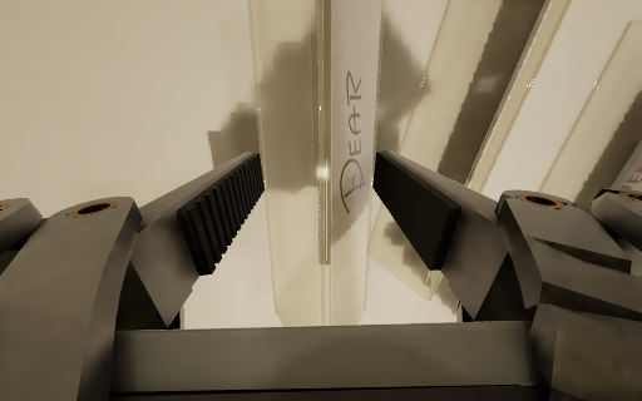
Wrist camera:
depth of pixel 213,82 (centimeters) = 12.7
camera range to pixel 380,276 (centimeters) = 17.6
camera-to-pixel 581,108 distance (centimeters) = 14.2
